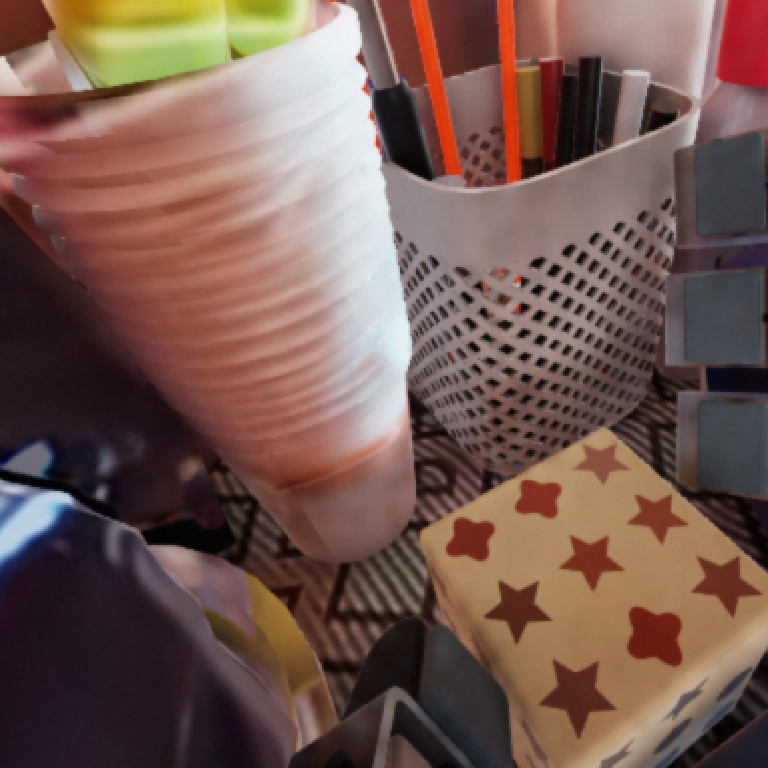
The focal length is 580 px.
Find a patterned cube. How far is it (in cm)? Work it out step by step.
Position in the image: (534, 581)
Edges: (531, 467), (690, 745)
Apparent size = sqrt((690 - 531)**2 + (745 - 467)**2) = 320 px
Physical size ~ 7.2 cm
Distance = focal length * physical size / apparent size = 580 * 7.2 / 320 = 13.1 cm
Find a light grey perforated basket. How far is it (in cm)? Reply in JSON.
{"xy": [492, 239], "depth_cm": 14.5}
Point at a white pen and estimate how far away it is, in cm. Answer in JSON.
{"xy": [633, 116], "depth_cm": 18.3}
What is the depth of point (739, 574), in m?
0.117
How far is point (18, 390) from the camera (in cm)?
12.1
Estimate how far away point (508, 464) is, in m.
0.207
